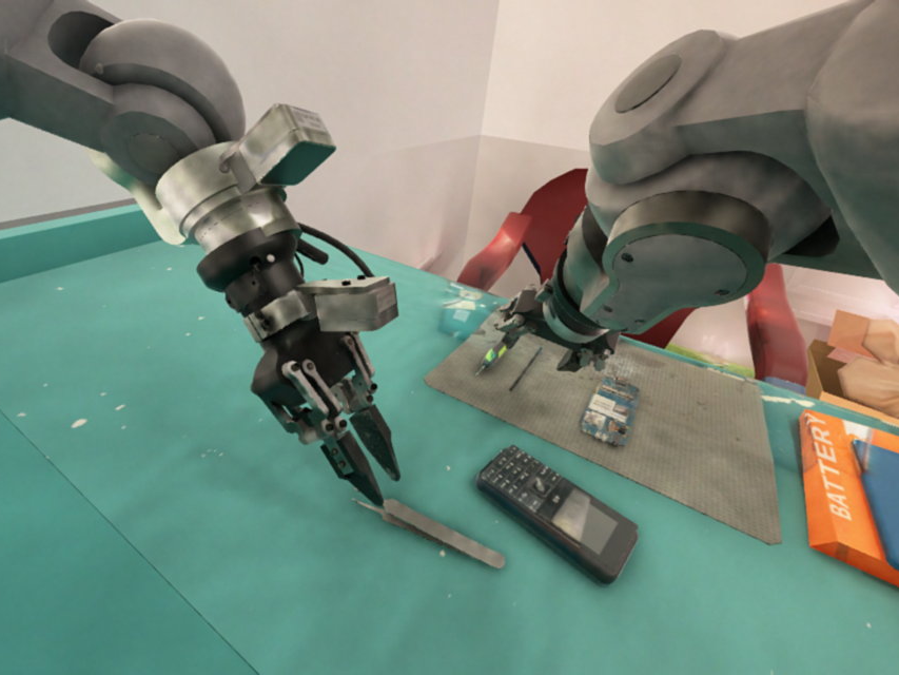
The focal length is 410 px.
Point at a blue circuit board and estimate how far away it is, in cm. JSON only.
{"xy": [618, 401], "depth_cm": 48.0}
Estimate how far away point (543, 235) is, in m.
1.222
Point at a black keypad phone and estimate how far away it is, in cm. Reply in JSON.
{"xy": [516, 475], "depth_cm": 36.7}
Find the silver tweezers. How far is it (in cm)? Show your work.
Location: (394, 510)
Edge pixels: (383, 507), (502, 567)
Size in the image = √((502 − 383)² + (567 − 507)²) = 133 px
Actual size ≈ 10.0 cm
Distance = focal length × actual size ÷ size in the image = 410 × 10.0 ÷ 133 = 30.8 cm
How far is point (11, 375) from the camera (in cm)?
45.2
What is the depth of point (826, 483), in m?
0.380
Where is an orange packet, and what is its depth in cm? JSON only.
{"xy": [837, 527], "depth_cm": 34.2}
